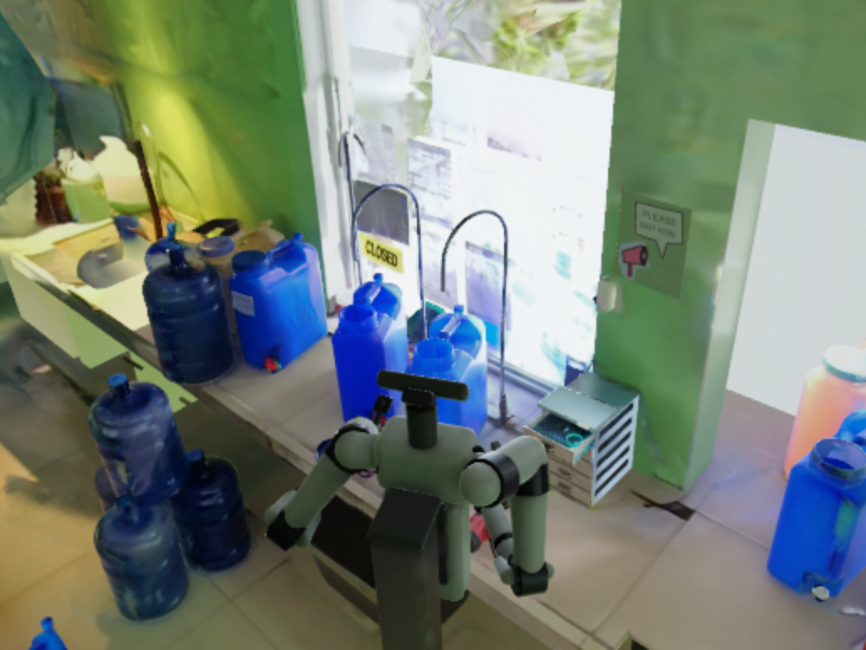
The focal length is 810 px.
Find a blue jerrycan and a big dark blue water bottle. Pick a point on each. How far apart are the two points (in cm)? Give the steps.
Blue jerrycan: pixel (292, 295), depth ≈ 283.8 cm
Big dark blue water bottle: pixel (173, 317), depth ≈ 268.0 cm
Difference across the image ≈ 37.6 cm
Depth difference = 283.8 − 268.0 = 15.8 cm
Total distance = √(difference across the image² + depth difference²) = √(37.6² + 15.8²) = 40.8 cm
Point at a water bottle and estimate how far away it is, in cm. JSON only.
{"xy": [153, 468], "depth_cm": 264.3}
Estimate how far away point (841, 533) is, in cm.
181.2
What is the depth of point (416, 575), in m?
1.527
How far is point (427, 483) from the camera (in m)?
1.595
